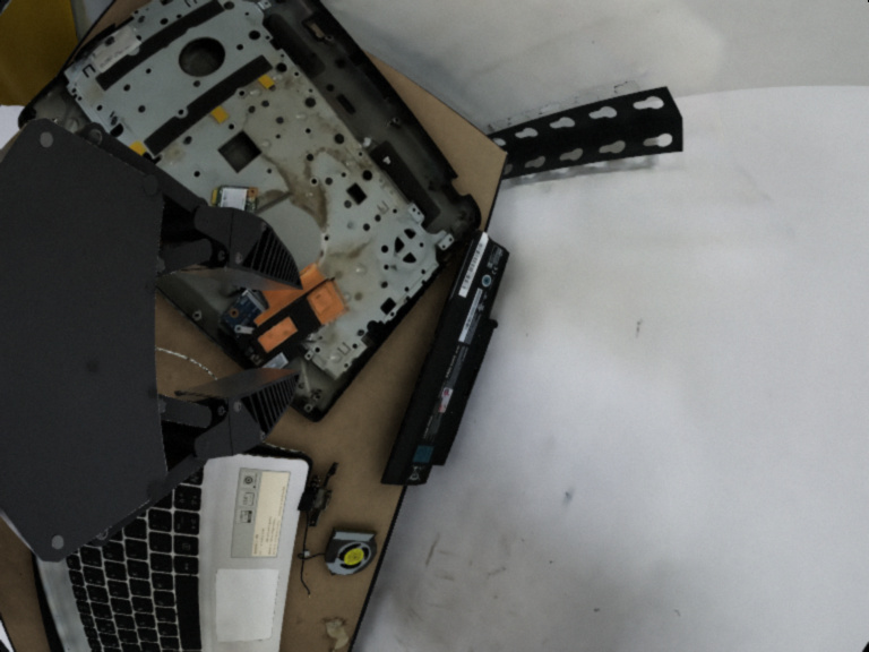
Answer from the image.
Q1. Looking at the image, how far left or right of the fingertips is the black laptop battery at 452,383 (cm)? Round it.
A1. right by 8 cm

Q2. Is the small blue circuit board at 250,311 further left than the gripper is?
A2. yes

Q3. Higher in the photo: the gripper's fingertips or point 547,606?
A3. the gripper's fingertips

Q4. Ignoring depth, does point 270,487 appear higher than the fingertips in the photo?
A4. no

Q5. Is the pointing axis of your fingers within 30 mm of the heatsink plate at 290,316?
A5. yes

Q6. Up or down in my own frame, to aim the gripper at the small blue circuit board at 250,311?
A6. up

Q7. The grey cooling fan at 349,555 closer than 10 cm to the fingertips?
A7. no

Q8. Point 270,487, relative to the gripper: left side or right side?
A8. left

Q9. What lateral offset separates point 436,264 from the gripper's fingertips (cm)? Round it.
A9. right by 7 cm

